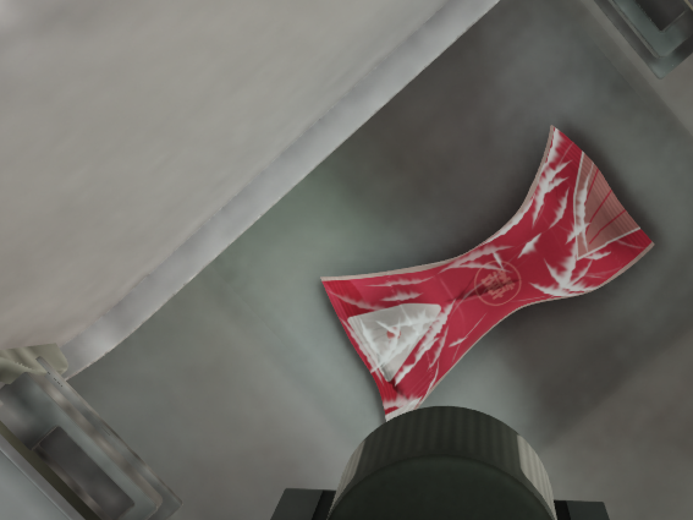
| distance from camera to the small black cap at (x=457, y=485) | 13.4 centimeters |
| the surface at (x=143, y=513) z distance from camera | 18.0 centimeters |
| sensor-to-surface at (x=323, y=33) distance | 15.8 centimeters |
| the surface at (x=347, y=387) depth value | 33.4 centimeters |
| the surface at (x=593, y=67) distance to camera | 31.3 centimeters |
